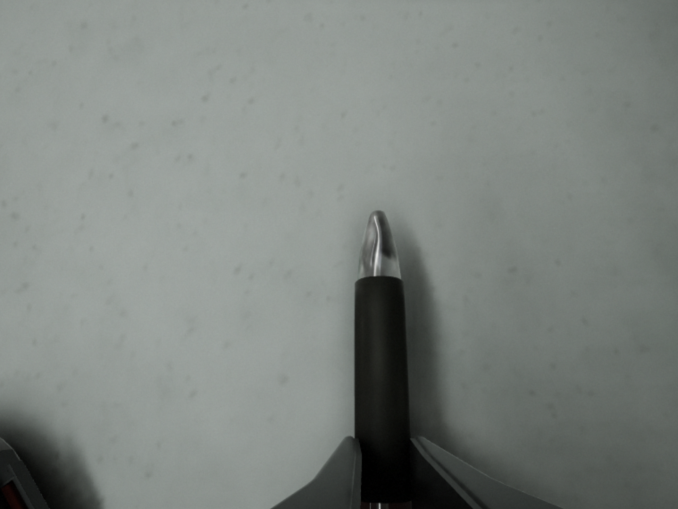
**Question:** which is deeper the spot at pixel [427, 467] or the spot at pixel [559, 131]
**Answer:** That's the spot at pixel [559, 131].

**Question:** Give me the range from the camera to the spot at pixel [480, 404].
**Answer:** Approximately 0.134 meters.

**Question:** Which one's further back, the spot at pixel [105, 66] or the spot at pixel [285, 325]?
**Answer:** The spot at pixel [105, 66] lies farther out.

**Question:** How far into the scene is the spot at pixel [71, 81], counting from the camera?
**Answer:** It's 0.166 meters away.

